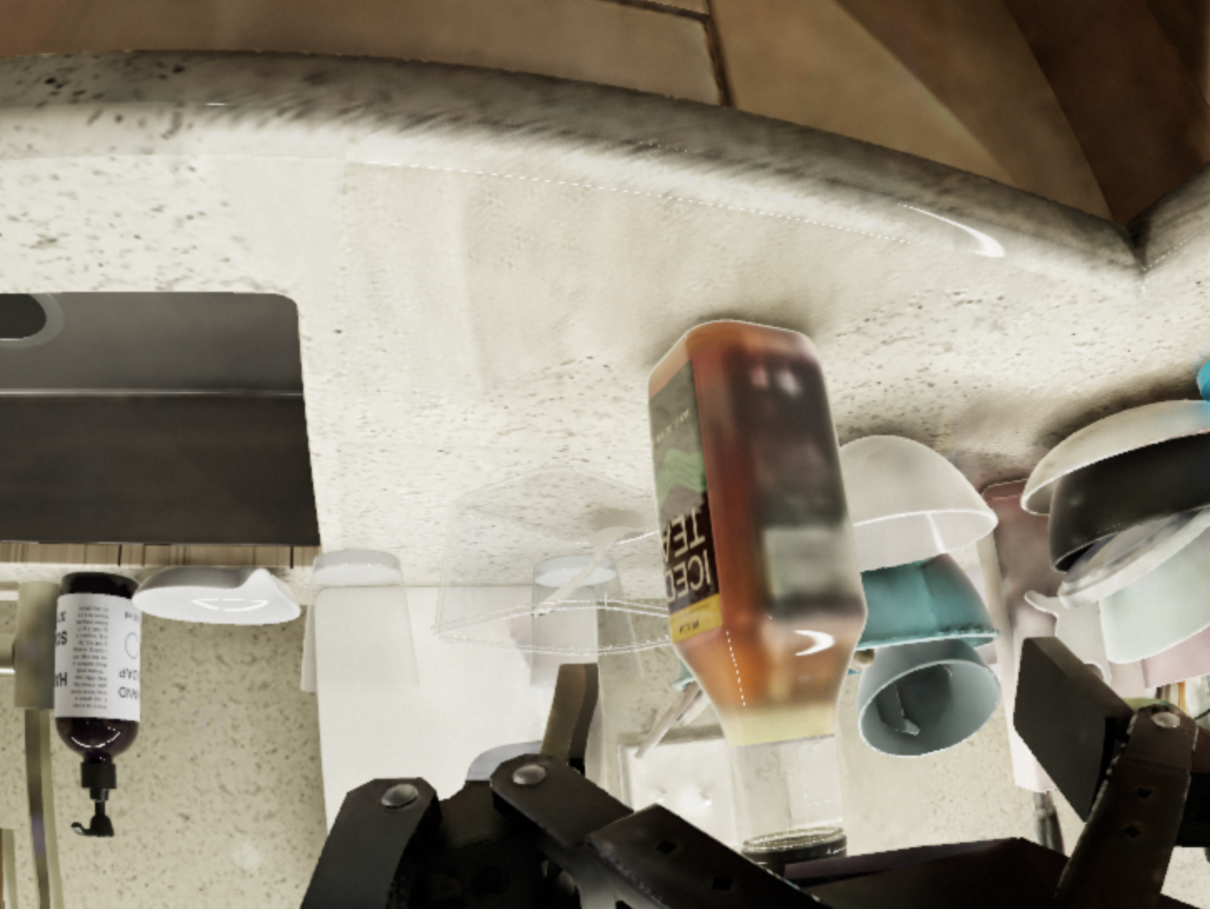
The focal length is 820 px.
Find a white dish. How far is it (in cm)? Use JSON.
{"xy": [165, 596], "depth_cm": 58.5}
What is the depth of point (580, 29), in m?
0.266
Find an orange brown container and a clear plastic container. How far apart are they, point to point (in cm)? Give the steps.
Orange brown container: pixel (750, 481), depth ~ 29.0 cm
Clear plastic container: pixel (494, 561), depth ~ 43.3 cm
Difference across the image ~ 12.8 cm
Depth difference = 43.3 - 29.0 = 14.3 cm
Total distance = sqrt(difference across the image**2 + depth difference**2) = sqrt(12.8**2 + 14.3**2) = 19.2 cm
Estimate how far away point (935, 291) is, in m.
0.307
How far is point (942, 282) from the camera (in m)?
0.301
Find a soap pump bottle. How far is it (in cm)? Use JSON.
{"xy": [105, 718], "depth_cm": 51.7}
